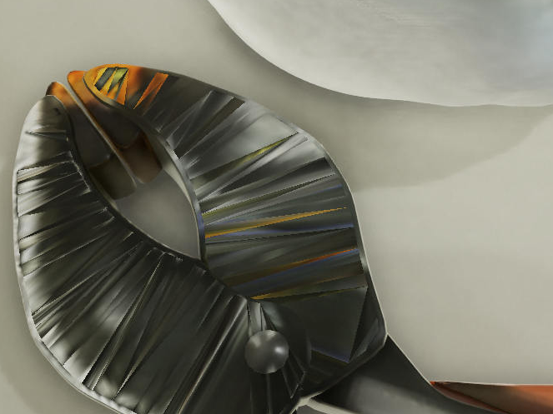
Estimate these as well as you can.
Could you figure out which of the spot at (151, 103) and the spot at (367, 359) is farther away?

The farther one is the spot at (151, 103).

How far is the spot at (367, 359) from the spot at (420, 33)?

Roughly 6.1 centimeters.

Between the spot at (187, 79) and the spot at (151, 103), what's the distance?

Around 1.0 centimeters.

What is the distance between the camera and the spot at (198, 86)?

Estimated at 13.1 centimeters.

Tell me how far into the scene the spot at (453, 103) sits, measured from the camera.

Looks like 13.8 centimeters.

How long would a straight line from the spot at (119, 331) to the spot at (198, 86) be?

Estimated: 5.6 centimeters.

